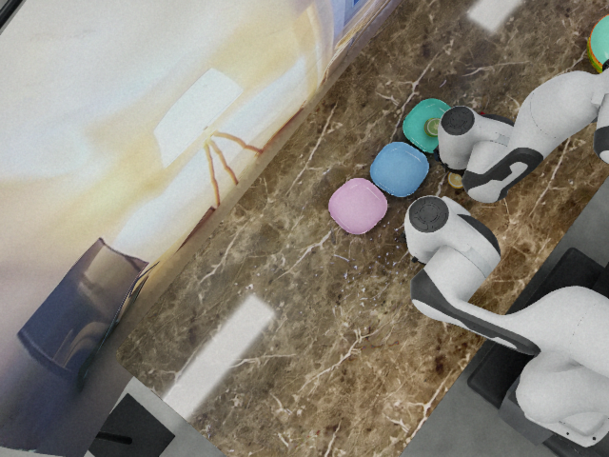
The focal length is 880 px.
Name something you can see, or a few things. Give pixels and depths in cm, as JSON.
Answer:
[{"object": "small blue dish", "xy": [393, 176], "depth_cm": 221.0}, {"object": "small pink dish", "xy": [366, 199], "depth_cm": 220.3}]

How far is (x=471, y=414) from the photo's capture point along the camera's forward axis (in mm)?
2728

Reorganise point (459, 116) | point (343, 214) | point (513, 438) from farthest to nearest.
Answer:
1. point (513, 438)
2. point (343, 214)
3. point (459, 116)

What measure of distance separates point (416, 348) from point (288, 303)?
12.94 inches

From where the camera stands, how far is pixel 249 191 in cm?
226.4

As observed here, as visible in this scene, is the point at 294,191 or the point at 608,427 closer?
the point at 608,427

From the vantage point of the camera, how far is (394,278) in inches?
84.07

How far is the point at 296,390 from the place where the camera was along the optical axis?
2.09 meters

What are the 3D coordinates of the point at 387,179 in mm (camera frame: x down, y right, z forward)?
(-123, 209, 2210)

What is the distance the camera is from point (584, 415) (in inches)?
74.42

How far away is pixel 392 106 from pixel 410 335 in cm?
59.7

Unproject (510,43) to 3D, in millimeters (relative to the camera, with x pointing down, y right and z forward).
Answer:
(-476, 530, 2269)

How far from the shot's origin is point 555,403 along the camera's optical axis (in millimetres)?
1617

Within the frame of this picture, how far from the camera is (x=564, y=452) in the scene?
252.0cm

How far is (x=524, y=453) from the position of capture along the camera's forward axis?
2669 millimetres

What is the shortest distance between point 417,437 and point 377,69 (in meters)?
1.16

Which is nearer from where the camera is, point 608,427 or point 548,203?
point 608,427

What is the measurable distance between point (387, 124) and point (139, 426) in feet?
4.37
